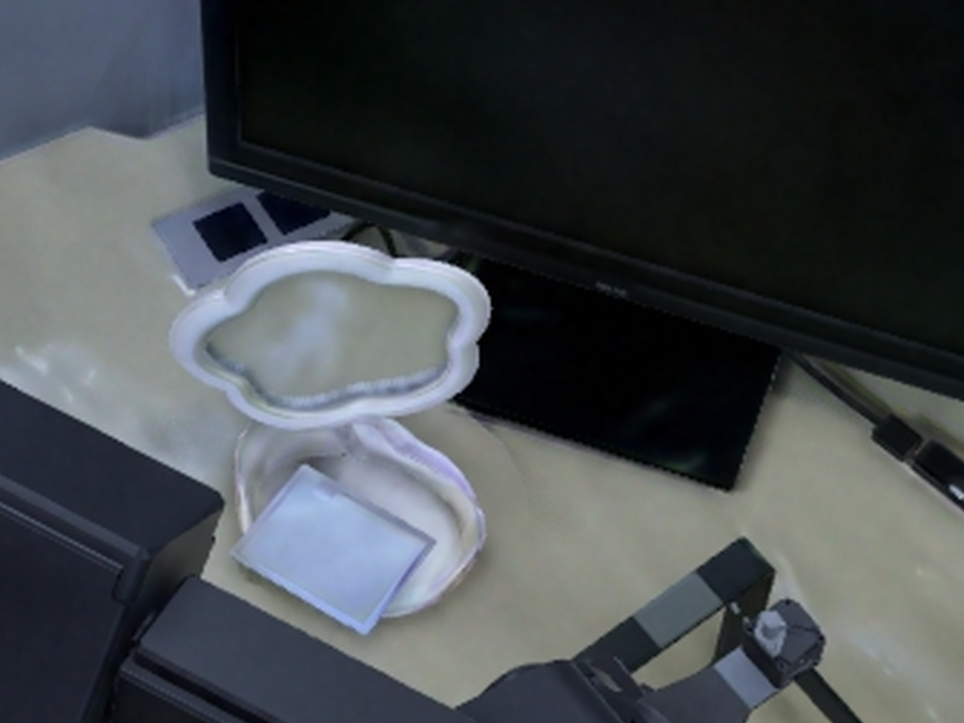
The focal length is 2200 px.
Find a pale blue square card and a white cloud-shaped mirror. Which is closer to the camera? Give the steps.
Pale blue square card: at (362, 540), depth ≈ 128.5 cm
White cloud-shaped mirror: at (351, 314), depth ≈ 110.8 cm
Compare the depths: 110.8 < 128.5
Closer: white cloud-shaped mirror
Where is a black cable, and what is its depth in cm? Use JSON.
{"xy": [896, 431], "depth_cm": 134.3}
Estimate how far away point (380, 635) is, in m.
1.26
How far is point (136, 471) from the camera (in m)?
0.84
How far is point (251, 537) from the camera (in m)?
1.27
